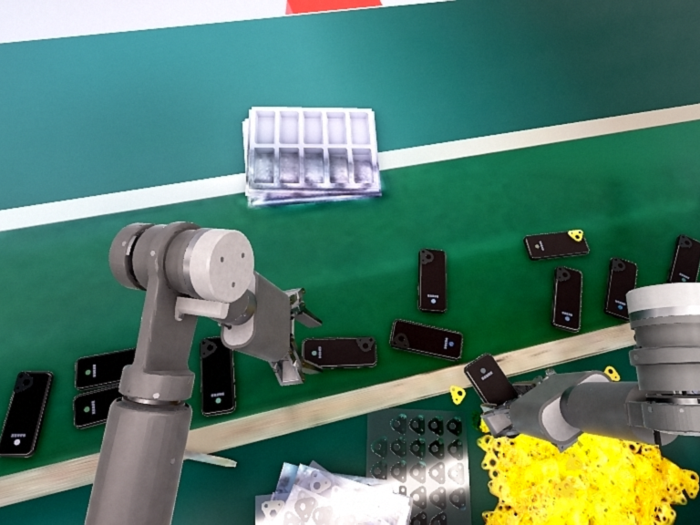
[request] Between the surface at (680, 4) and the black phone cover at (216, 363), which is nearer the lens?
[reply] The black phone cover at (216, 363)
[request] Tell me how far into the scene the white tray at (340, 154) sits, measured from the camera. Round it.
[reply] 0.88 metres
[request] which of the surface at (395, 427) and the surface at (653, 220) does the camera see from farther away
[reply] The surface at (653, 220)
